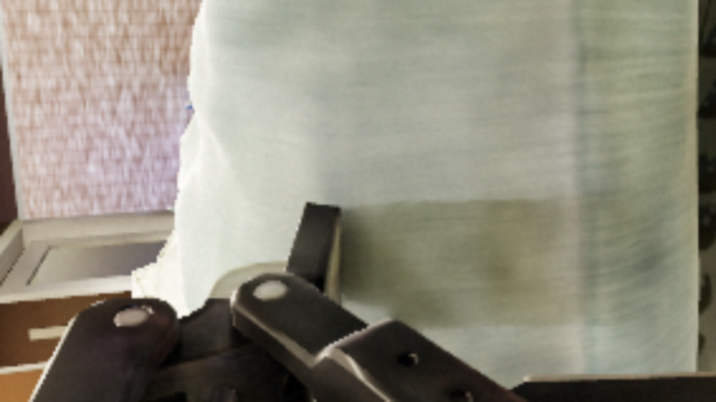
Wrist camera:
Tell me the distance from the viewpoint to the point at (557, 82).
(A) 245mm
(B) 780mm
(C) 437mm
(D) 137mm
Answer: D
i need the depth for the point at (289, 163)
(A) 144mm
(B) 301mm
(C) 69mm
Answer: A
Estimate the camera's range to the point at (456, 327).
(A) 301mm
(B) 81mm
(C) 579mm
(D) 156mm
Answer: D
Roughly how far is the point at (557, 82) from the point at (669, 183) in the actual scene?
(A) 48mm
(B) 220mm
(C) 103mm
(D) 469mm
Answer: A
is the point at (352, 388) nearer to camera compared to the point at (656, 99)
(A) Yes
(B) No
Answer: A
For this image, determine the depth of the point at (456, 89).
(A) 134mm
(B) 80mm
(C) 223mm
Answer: A
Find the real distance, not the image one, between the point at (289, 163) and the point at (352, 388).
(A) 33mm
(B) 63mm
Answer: B
